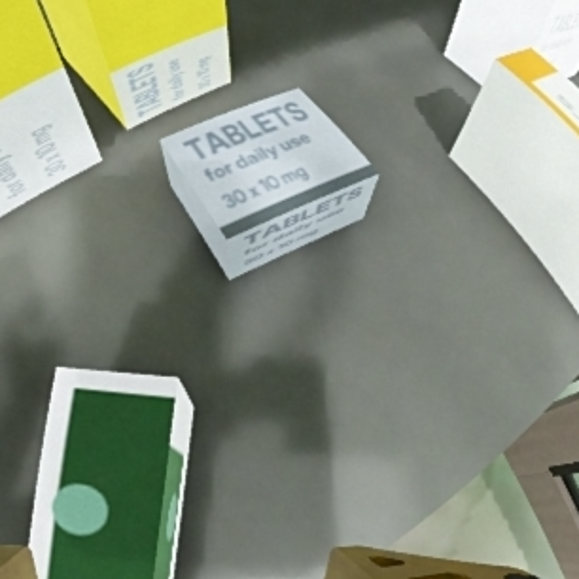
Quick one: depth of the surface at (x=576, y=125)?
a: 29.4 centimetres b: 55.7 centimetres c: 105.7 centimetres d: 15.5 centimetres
d: 15.5 centimetres
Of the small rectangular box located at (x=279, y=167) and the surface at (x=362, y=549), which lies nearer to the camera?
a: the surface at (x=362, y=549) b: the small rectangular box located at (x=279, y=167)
a: the surface at (x=362, y=549)
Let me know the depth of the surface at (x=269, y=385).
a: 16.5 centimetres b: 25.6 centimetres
a: 16.5 centimetres
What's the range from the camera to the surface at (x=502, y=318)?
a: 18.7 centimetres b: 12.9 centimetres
a: 18.7 centimetres
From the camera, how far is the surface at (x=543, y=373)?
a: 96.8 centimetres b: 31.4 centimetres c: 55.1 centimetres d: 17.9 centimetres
d: 17.9 centimetres
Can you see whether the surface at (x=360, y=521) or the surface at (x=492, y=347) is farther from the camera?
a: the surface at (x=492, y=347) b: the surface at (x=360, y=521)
a: the surface at (x=492, y=347)
